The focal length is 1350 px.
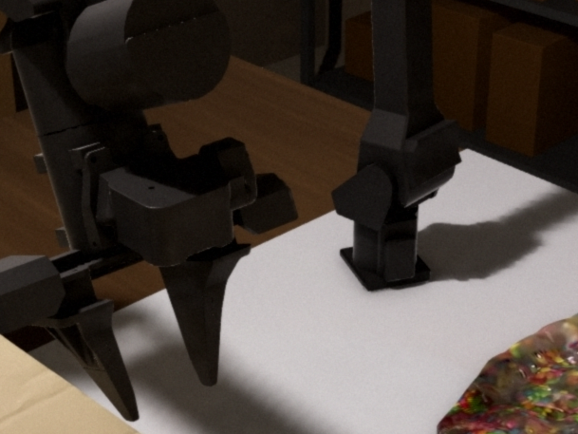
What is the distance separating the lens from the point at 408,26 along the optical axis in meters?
1.091

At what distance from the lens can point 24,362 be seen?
0.831m

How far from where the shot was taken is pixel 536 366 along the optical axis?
1076 mm

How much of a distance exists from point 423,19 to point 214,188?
50.8 centimetres

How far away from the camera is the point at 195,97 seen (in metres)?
0.616

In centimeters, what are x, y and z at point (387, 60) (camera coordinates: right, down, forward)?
(8.1, -12.9, 111.2)

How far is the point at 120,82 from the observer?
0.613 m

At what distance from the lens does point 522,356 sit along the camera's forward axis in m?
1.082

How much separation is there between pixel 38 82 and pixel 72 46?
0.044m

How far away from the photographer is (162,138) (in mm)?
686

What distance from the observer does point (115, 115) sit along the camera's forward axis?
0.687 m

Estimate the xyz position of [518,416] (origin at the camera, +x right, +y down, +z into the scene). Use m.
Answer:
(0.167, 0.145, 1.001)

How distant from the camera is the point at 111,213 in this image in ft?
2.145

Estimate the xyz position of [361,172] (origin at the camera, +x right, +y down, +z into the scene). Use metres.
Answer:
(0.061, -0.038, 1.149)
